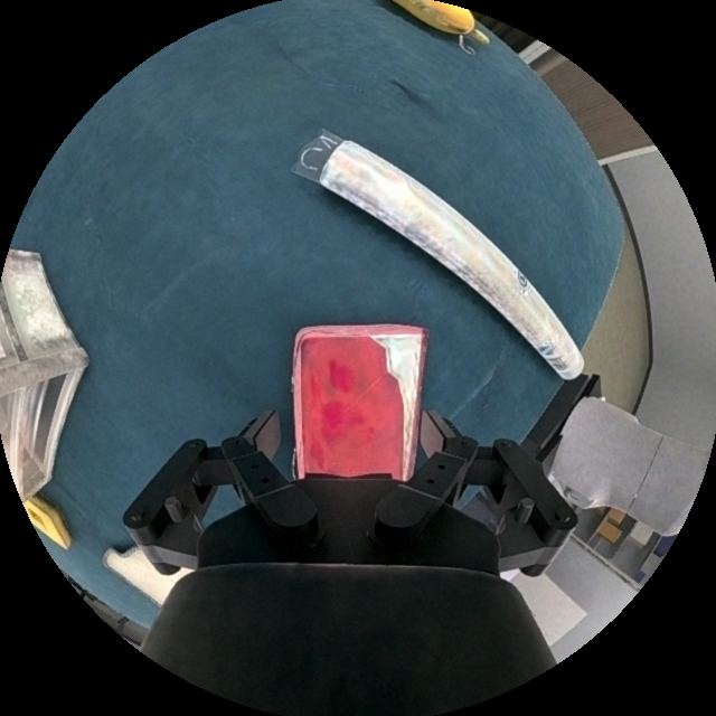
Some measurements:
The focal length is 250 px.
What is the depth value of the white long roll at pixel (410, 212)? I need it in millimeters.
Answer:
129
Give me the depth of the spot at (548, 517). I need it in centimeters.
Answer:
4.7
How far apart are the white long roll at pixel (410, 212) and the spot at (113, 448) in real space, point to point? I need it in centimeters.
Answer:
29.0
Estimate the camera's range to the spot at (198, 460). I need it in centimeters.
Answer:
8.2
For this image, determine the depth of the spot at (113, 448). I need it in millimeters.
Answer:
133
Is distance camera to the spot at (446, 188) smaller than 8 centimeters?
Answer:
Nope
